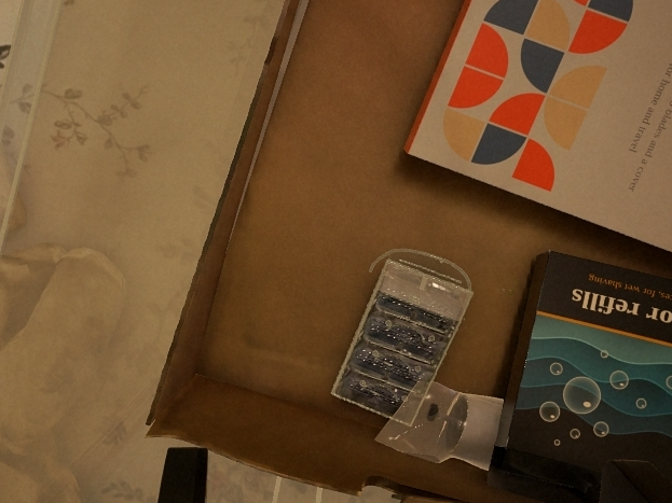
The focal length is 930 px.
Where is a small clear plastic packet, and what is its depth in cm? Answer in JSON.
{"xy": [443, 430], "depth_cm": 45.2}
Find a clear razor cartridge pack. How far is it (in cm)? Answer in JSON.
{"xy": [400, 354], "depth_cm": 46.6}
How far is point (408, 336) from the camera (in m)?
0.47
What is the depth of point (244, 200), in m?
0.49
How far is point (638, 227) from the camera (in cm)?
41.9
